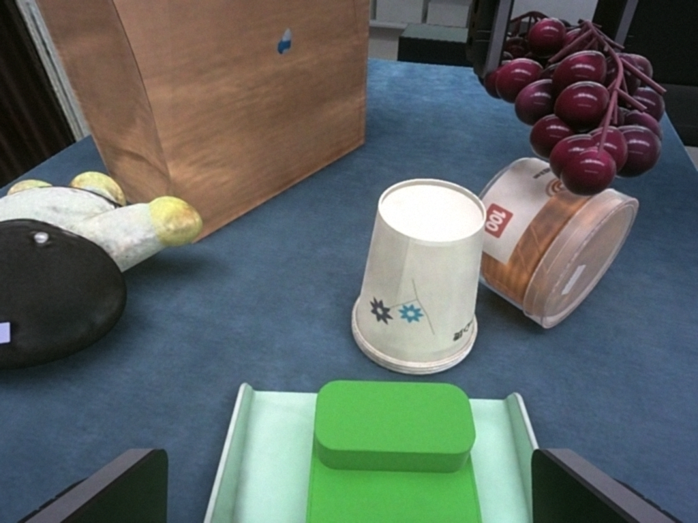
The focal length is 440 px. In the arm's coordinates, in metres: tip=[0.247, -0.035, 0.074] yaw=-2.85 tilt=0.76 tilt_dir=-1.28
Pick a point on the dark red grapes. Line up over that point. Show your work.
Dark red grapes: pixel (595, 122)
Where the gripper would land: below the picture
Offset right in the picture: about 0.091 m
Offset up in the picture: about 0.116 m
Picture right, in the arm's axes = (cos(yaw), sin(yaw)) = (cos(-2.85), sin(-2.85)) = (-0.958, -0.287)
Picture up, in the arm's axes = (-sin(yaw), cos(yaw)) = (0.287, -0.958)
Move = offset right * picture right + offset up * picture up = 0.091 * (-0.958, -0.287) + 0.116 * (0.287, -0.958) = (-0.054, -0.137) m
Target = tip + move = (0.247, -0.035) + (-0.054, -0.137) = (0.193, -0.172) m
Length of the move = sqrt((-0.054)^2 + (-0.137)^2) = 0.147 m
Lined up to begin with (within 0.02 m)? 0.147 >= 0.02, so no
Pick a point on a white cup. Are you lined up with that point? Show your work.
White cup: pixel (436, 224)
Where the gripper would land: below the picture
Offset right in the picture: about 0.041 m
Offset up in the picture: about 0.121 m
Picture right, in the arm's axes = (cos(yaw), sin(yaw)) = (cos(-2.85), sin(-2.85)) = (-0.958, -0.287)
Picture up, in the arm's axes = (-sin(yaw), cos(yaw)) = (0.287, -0.958)
Move = offset right * picture right + offset up * picture up = 0.041 * (-0.958, -0.287) + 0.121 * (0.287, -0.958) = (-0.005, -0.128) m
Target = tip + move = (0.247, -0.035) + (-0.005, -0.128) = (0.242, -0.163) m
Length of the move = sqrt((-0.005)^2 + (-0.128)^2) = 0.128 m
Lined up (within 0.02 m)? 0.128 >= 0.02, so no
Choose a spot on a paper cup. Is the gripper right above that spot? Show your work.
Paper cup: pixel (410, 372)
Where the gripper would land: below the picture
Offset right in the picture: about 0.034 m
Offset up in the picture: about 0.096 m
Picture right, in the arm's axes = (cos(yaw), sin(yaw)) = (cos(-2.85), sin(-2.85)) = (-0.958, -0.287)
Picture up, in the arm's axes = (-sin(yaw), cos(yaw)) = (0.287, -0.958)
Move = offset right * picture right + offset up * picture up = 0.034 * (-0.958, -0.287) + 0.096 * (0.287, -0.958) = (-0.005, -0.102) m
Target = tip + move = (0.247, -0.035) + (-0.005, -0.102) = (0.242, -0.137) m
Length of the move = sqrt((-0.005)^2 + (-0.102)^2) = 0.102 m
Lined up (within 0.02 m)? 0.102 >= 0.02, so no
